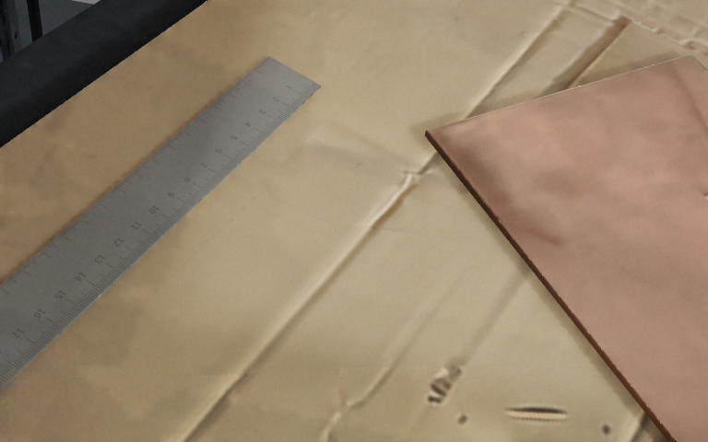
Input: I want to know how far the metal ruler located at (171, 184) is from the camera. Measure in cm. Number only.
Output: 38.4
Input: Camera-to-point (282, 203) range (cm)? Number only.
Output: 38.7
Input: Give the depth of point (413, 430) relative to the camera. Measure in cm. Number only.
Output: 32.8
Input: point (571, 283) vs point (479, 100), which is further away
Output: point (479, 100)
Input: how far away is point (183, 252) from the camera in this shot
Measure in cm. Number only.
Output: 36.4
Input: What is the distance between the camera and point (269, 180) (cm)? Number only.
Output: 39.4
